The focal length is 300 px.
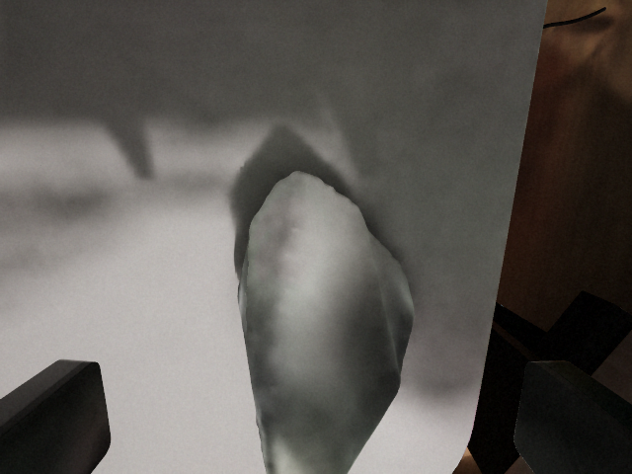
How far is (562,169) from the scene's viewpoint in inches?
33.01

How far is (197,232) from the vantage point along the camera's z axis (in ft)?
0.45

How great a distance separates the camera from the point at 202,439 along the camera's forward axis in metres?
0.16

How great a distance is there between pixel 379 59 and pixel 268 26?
4.7cm

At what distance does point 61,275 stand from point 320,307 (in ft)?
0.43

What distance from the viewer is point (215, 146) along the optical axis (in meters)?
0.13

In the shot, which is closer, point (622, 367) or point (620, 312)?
point (622, 367)

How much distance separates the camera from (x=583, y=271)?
906mm

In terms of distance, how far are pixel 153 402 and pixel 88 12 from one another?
0.18m

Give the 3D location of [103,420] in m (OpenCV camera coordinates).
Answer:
(-0.043, 0.037, 0.060)

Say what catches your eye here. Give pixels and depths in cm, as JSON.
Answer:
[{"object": "tissue", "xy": [291, 301], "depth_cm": 8.4}]

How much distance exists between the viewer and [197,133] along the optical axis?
0.419ft

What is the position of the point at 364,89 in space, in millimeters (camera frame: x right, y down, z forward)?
(21, -63, 125)

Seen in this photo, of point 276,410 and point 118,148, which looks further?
point 118,148

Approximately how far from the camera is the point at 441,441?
0.17 m

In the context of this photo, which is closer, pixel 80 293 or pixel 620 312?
pixel 80 293

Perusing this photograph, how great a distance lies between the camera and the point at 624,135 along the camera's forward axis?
0.82 m
